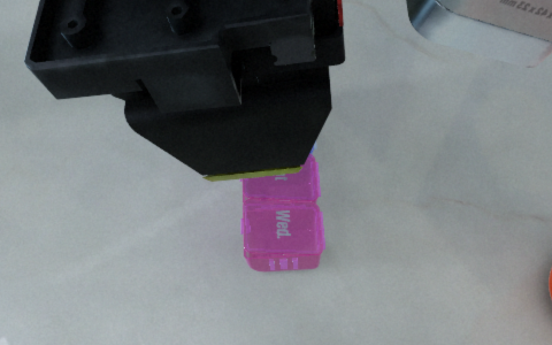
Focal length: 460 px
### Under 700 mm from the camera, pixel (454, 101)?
Yes

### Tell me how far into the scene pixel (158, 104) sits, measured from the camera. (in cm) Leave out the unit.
10.9

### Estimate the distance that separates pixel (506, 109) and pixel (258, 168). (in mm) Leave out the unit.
196

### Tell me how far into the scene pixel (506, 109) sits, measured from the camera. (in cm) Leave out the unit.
28.6

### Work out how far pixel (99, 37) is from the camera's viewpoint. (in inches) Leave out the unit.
4.2

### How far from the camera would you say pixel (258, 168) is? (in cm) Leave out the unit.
16.1

